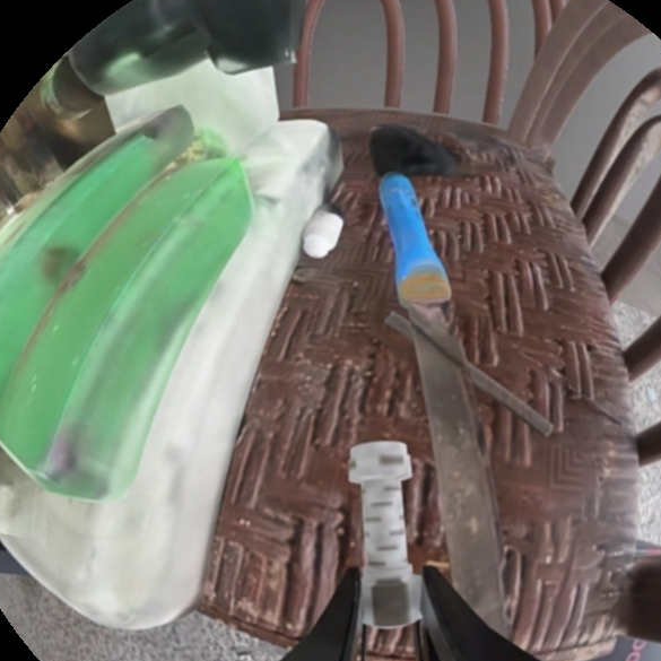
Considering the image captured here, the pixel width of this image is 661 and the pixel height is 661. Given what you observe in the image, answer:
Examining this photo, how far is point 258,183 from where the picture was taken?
0.448ft

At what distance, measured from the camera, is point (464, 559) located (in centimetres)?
7.0

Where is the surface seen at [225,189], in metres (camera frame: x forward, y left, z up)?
(0.080, 0.032, 0.042)

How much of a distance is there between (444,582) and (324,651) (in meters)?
0.039

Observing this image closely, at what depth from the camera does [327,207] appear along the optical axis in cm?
16.0

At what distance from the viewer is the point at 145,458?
0.068m

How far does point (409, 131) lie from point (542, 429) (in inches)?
9.95

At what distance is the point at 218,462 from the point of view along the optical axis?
0.316ft

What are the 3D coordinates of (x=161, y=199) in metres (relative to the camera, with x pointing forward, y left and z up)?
(0.074, 0.050, 0.039)

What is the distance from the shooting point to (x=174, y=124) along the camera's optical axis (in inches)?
3.43

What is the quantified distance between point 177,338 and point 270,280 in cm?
6.9

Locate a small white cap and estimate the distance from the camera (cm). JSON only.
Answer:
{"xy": [319, 227], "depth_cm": 15.1}

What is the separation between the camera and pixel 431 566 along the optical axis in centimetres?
6.3

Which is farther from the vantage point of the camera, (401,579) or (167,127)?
(167,127)

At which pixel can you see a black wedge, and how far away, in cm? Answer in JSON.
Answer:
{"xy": [448, 153], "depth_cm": 21.3}

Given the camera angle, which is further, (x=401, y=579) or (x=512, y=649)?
(x=401, y=579)

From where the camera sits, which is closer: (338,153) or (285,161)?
(285,161)

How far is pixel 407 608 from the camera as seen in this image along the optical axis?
0.050 metres

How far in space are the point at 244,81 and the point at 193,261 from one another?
0.153 meters

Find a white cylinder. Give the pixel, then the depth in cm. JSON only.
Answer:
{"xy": [382, 583], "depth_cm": 5.7}

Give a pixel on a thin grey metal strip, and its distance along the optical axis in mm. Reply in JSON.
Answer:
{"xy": [509, 402], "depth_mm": 101}
